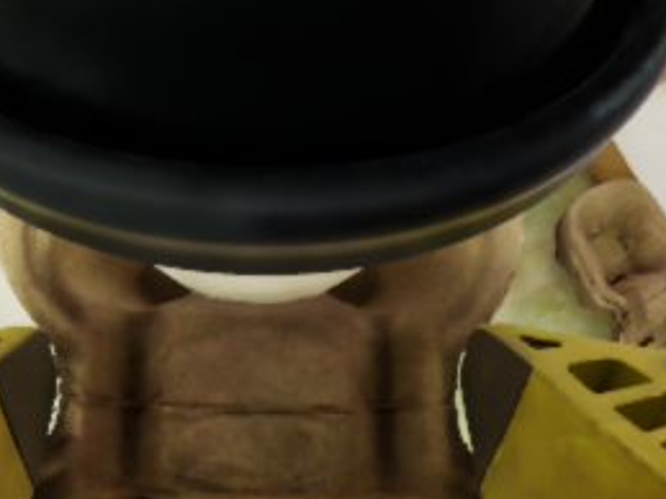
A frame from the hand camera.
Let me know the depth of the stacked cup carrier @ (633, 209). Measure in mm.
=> ~476 millimeters
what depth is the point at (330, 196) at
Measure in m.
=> ~0.028 meters
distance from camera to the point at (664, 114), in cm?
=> ~55.6 centimeters
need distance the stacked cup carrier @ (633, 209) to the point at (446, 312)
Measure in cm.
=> ~45.1 centimeters
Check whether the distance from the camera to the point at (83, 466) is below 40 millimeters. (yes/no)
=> no
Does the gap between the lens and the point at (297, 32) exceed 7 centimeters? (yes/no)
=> no
